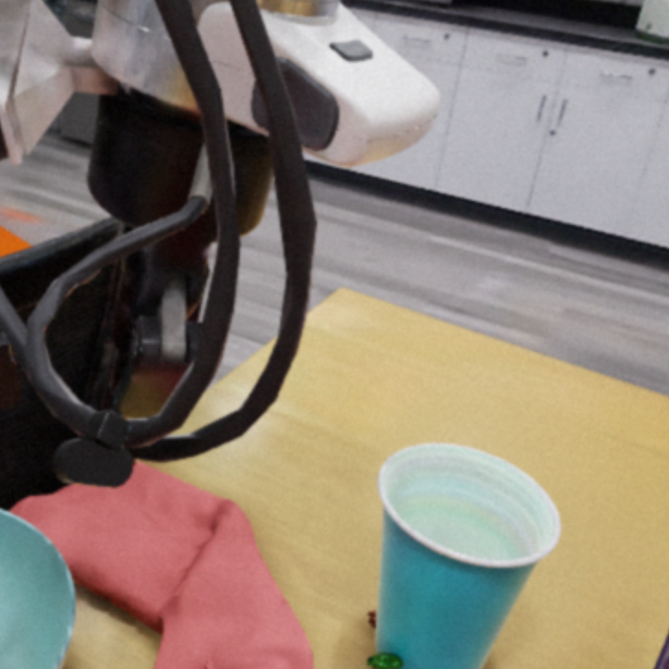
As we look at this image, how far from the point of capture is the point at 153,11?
260mm

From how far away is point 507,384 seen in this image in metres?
0.833

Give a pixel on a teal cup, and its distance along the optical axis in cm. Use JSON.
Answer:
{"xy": [489, 529], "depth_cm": 51.7}

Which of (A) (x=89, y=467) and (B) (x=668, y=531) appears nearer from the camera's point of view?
(A) (x=89, y=467)

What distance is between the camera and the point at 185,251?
1.025 feet

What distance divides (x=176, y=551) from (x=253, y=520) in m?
0.071

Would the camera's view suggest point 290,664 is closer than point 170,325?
No

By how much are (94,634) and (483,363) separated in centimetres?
49.2

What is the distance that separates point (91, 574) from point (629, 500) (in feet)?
1.393

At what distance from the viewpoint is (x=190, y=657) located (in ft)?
1.494

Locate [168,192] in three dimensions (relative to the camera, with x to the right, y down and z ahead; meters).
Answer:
(-0.061, -0.052, 0.298)

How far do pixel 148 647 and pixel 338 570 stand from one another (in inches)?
5.44

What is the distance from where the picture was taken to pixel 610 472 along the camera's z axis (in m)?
0.729

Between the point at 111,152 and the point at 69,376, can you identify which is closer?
the point at 111,152

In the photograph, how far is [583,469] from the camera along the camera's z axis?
0.727 metres

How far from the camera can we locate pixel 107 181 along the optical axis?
305 mm

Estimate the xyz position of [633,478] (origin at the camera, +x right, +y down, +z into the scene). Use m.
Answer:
(0.242, 0.115, 0.728)

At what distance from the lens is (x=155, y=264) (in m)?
0.313
